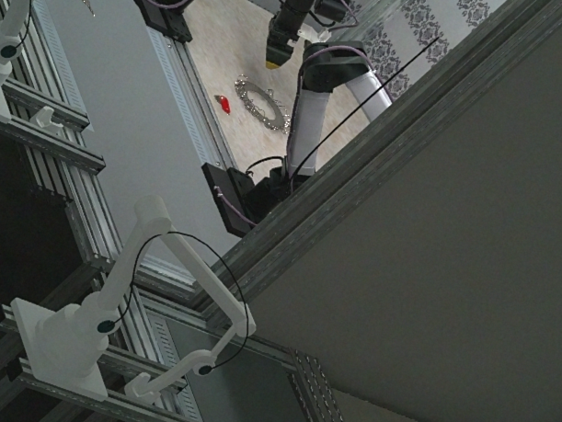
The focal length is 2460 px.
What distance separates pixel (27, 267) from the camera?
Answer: 5.84 m.
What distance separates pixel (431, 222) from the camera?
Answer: 4.56 m.
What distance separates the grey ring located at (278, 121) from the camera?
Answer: 5.39 m.
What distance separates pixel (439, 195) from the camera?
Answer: 4.50 m.
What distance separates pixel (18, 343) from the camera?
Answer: 4.52 m.
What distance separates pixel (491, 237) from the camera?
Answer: 4.65 m.
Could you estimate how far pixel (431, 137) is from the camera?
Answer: 4.32 m.
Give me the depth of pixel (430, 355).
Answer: 4.88 m.
